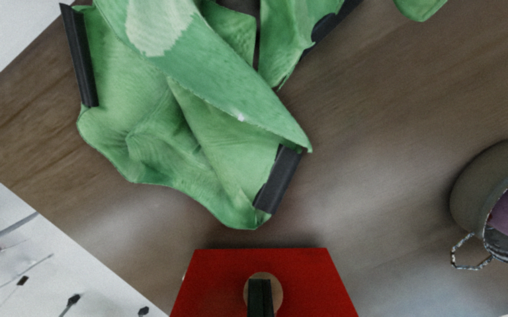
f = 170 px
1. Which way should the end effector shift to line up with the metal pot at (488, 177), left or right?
right
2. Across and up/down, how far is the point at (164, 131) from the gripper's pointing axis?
54mm to the left, then 87mm up
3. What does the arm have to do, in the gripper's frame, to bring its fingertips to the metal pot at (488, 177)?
156mm to the right, then 57mm up, then 30mm forward
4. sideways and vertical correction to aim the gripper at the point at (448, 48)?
116mm to the right, then 138mm up
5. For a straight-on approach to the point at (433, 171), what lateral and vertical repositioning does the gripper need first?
137mm to the right, then 59mm up
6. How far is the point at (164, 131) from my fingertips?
103mm
